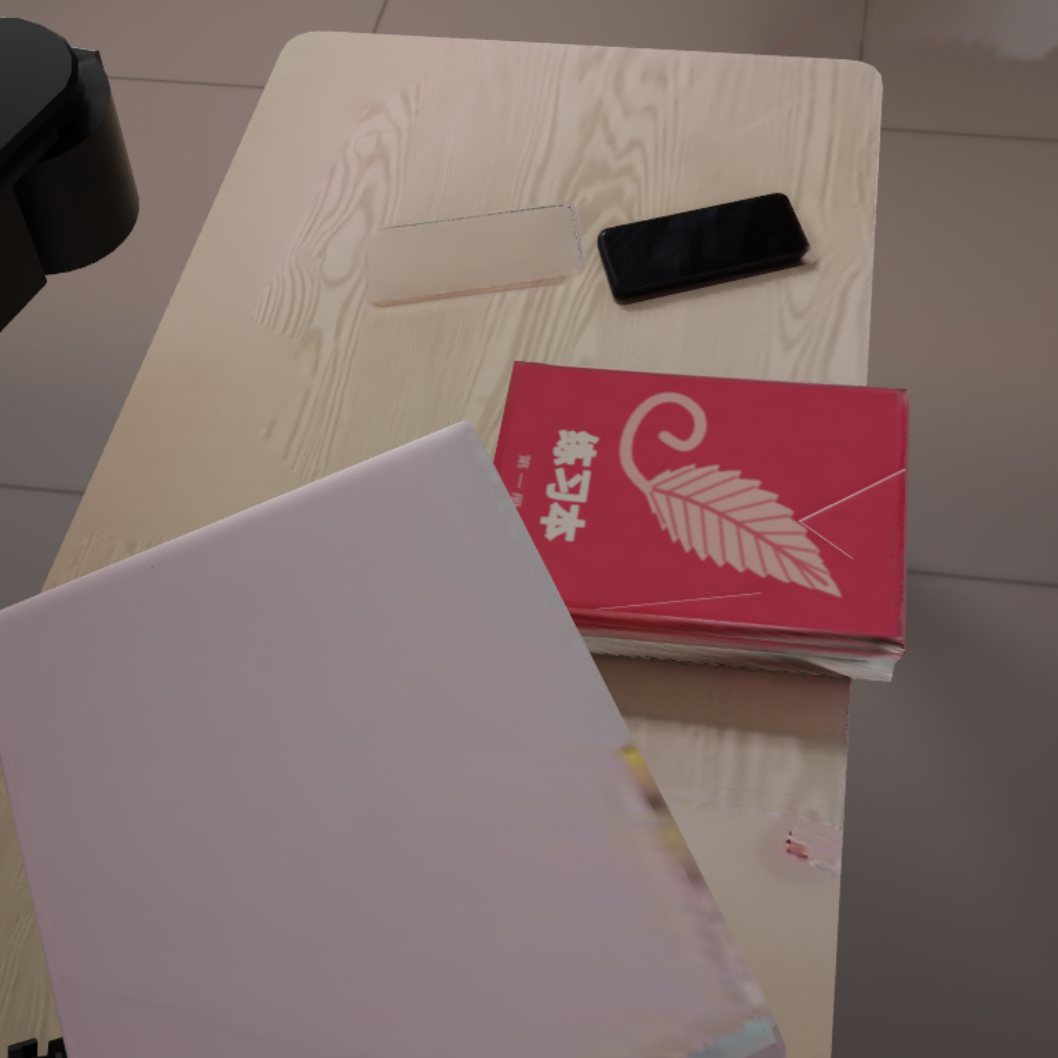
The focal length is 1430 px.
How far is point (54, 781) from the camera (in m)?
0.591
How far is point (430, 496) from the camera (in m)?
0.667
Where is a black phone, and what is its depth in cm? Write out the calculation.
Position in the image: (761, 236)
Edges: (603, 269), (801, 225)
Apparent size = √((801 − 603)² + (269 − 225)²) = 203 px
Actual size ≈ 17.2 cm
Distance from the camera = focal length × actual size / apparent size = 1430 × 17.2 / 203 = 121.2 cm
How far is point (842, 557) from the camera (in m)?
0.969
